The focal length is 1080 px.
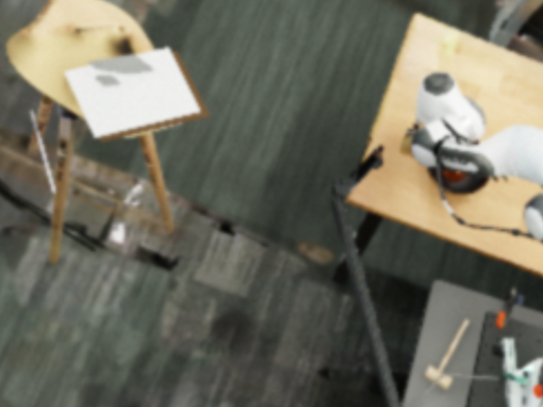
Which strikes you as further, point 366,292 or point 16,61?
point 16,61

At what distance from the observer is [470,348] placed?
260.1 centimetres

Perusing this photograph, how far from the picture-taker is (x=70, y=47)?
272.2 cm

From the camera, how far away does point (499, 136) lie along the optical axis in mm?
2223

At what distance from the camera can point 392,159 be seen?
2757 millimetres

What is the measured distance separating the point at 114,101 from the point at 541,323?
46.61 inches

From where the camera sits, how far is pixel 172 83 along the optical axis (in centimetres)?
267.7

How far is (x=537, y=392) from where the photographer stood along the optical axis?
7.841 ft

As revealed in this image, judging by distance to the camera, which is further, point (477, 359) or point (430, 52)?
point (430, 52)

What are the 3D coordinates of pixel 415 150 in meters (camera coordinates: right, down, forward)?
(0.321, -0.119, 2.393)

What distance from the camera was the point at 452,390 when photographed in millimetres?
2556

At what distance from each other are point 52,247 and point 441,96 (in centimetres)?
137.9

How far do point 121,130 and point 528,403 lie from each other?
1151mm

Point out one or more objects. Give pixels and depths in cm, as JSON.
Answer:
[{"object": "clipboard", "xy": [161, 103], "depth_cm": 265.2}, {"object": "stool", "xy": [63, 21], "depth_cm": 273.2}]

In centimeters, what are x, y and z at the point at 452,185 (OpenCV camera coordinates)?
(46.4, -4.5, 273.3)

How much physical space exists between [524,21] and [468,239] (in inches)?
27.30

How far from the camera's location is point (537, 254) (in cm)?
270.2

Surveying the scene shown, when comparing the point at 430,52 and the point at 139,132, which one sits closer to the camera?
the point at 139,132
